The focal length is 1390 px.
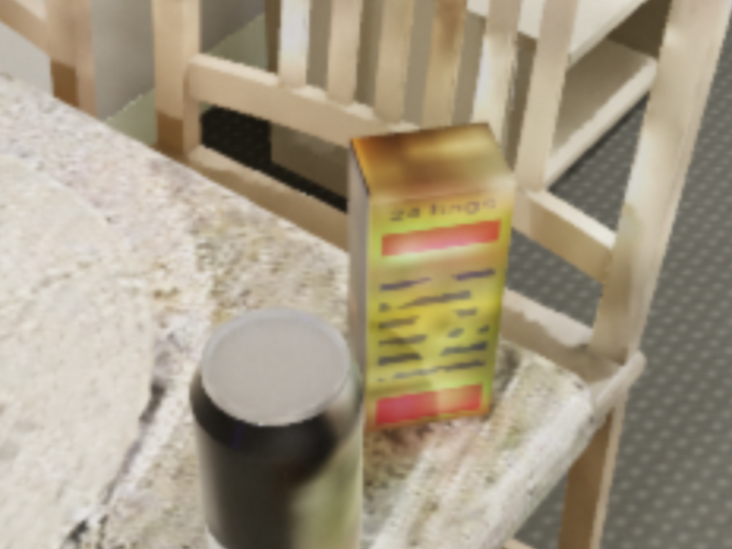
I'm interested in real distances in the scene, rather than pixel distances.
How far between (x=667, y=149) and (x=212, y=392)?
0.54m

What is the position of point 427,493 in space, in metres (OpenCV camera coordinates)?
(0.028, 0.099, 0.622)

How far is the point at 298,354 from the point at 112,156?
0.31m

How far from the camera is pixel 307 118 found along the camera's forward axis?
1172 mm

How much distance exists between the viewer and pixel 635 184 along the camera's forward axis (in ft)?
3.22

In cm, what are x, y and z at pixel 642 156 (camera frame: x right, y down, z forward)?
(19.2, -8.2, 96.5)

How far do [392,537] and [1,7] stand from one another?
83.6 cm

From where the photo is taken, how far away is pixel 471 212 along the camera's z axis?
56.3 cm

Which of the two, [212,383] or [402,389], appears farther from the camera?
[402,389]

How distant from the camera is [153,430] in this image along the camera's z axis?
2.122 ft

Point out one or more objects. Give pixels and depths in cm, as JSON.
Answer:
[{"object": "black can", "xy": [282, 414], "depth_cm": 49.5}, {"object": "wooden chair", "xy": [698, 26], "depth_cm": 89.1}]

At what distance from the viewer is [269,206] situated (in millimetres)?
1201

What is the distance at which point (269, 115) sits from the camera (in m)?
1.19

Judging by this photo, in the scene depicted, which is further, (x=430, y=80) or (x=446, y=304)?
(x=430, y=80)

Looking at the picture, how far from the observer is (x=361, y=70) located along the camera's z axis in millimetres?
2055

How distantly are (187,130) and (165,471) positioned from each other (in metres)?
0.65

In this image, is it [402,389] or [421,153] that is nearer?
[421,153]

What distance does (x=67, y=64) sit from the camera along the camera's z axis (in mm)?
1227
